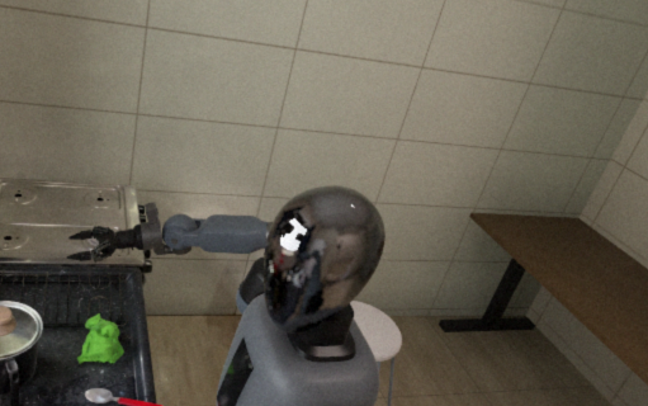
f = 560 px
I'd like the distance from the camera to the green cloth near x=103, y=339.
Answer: It's roughly 129.2 cm from the lens.
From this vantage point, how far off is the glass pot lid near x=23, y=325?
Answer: 115.4 cm, roughly.
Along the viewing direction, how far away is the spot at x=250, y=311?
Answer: Around 95.9 cm.
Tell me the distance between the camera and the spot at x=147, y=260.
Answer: It's roughly 173.3 cm from the lens.
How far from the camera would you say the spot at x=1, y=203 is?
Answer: I'd say 172.7 cm.
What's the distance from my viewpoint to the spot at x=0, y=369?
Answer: Estimated at 110.2 cm.
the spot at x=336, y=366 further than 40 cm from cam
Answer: Yep.
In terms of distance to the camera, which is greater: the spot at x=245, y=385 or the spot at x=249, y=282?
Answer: the spot at x=249, y=282
